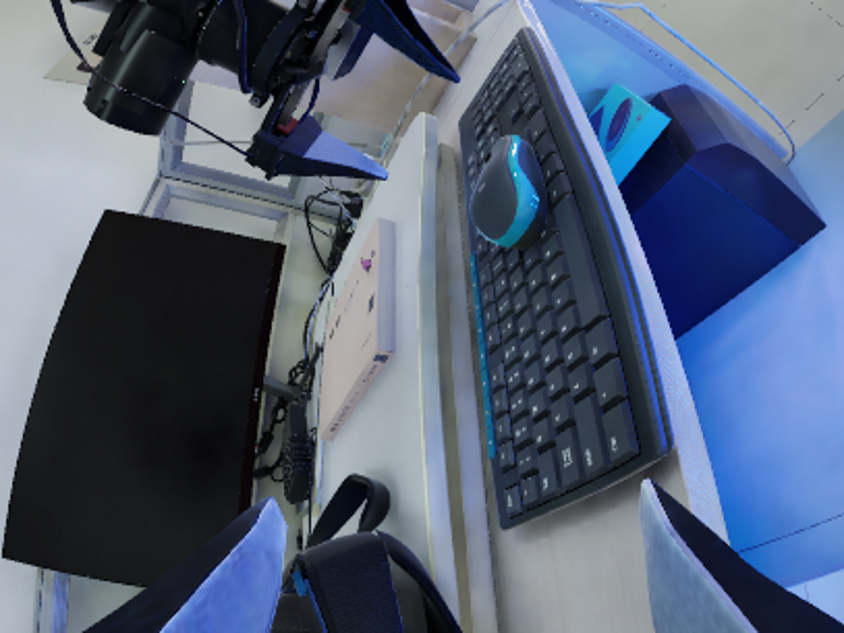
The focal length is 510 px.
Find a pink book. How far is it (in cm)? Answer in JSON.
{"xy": [372, 318], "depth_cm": 45.0}
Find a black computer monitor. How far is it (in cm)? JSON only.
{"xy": [148, 391], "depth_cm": 57.2}
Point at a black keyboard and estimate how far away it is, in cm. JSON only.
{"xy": [587, 343], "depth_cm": 26.7}
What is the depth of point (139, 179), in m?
0.87
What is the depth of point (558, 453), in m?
0.27
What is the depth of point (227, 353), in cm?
65.2
